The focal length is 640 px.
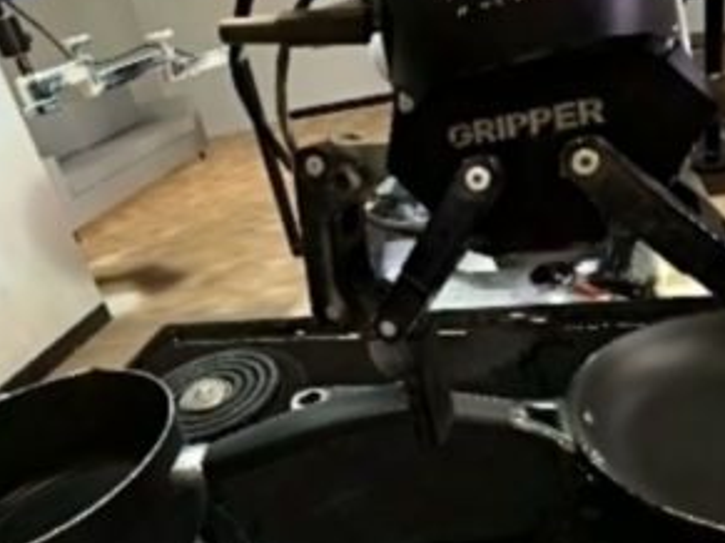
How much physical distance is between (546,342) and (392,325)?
426 mm

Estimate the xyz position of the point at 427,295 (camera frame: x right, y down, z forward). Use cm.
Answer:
(1.9, 0.7, 19.1)

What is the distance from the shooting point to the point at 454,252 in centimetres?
17.9

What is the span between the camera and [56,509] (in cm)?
49.6

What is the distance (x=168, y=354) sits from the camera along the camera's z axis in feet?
2.382

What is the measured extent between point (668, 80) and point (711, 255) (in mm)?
42

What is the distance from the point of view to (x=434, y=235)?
0.588ft

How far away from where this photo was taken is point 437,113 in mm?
175

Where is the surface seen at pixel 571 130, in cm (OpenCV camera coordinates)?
(5.2, -3.5, 16.3)

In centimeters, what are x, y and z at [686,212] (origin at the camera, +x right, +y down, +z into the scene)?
(7.5, -1.3, 15.3)

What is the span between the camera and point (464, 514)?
1.414ft

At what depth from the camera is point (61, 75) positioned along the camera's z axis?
73.1 cm

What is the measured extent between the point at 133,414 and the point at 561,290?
0.618 m

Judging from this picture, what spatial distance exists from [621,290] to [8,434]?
2.358 ft

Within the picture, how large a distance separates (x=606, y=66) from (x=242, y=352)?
561 mm

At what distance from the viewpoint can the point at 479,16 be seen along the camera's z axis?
0.140m

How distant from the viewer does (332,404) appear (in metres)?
0.397

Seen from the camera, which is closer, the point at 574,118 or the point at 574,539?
the point at 574,118

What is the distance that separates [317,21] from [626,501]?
1.191ft
